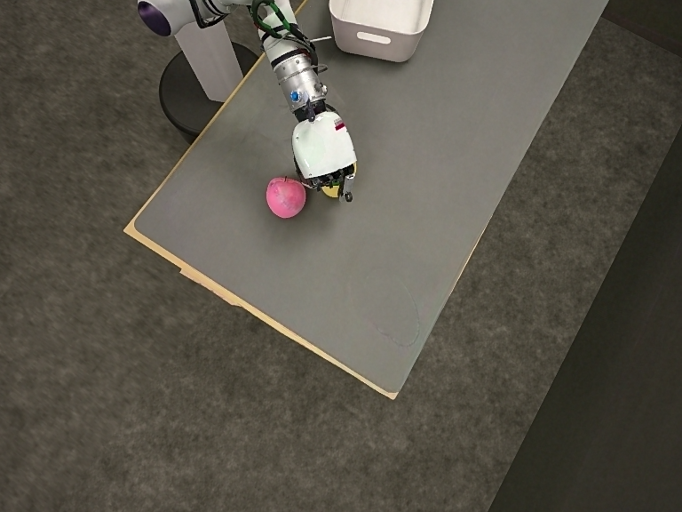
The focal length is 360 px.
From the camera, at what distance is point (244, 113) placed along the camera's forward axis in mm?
787

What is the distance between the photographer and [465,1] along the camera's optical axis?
2.812ft

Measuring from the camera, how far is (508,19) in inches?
33.38

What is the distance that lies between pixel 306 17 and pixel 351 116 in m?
0.28

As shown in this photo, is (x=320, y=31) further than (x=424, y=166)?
Yes

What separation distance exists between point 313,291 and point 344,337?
0.352 feet

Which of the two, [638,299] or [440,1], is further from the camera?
[638,299]

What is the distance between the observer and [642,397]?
1.01 meters

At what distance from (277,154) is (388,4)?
0.46 meters

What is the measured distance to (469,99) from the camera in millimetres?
802

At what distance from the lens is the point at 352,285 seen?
2.331 feet

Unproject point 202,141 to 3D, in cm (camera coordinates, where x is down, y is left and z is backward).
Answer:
(-24.5, 29.6, -77.2)

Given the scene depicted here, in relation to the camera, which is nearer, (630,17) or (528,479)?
(528,479)

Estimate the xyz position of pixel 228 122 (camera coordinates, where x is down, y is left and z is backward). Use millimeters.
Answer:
(-290, 244, -782)

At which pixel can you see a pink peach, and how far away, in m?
(278, 197), 0.670 m

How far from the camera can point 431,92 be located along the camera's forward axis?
80.4 cm

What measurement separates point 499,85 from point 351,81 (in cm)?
33.4

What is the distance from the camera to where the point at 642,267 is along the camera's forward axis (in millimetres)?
1329
